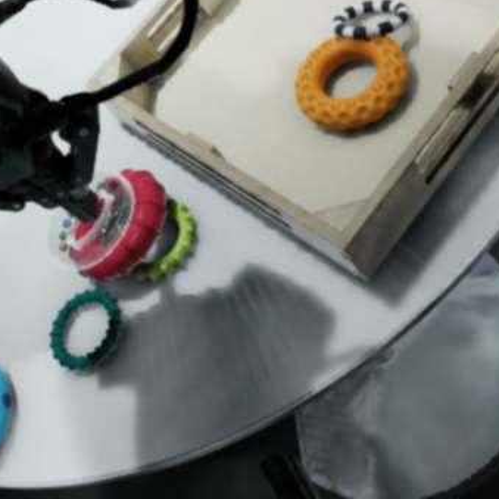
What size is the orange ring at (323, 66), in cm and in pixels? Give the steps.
True span: about 8.5 cm
Edges: (296, 82), (407, 82)
Apparent span = 407 - 296 = 111 px
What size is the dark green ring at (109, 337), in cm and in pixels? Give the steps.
True span: about 6.2 cm
Edges: (69, 369), (102, 291)
Apparent span = sqrt((102 - 69)^2 + (369 - 291)^2) = 85 px
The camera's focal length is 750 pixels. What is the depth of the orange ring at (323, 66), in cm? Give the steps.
Depth = focal length * true span / apparent span = 750 * 8.5 / 111 = 57.4 cm
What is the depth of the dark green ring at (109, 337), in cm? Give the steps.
Depth = focal length * true span / apparent span = 750 * 6.2 / 85 = 54.7 cm
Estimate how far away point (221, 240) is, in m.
0.569
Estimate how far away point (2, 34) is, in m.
0.858
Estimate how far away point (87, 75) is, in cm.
74.8
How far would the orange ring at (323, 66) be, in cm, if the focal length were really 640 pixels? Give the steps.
Depth = focal length * true span / apparent span = 640 * 8.5 / 111 = 49.0 cm
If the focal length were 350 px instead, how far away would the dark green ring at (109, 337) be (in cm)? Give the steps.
Depth = focal length * true span / apparent span = 350 * 6.2 / 85 = 25.5 cm
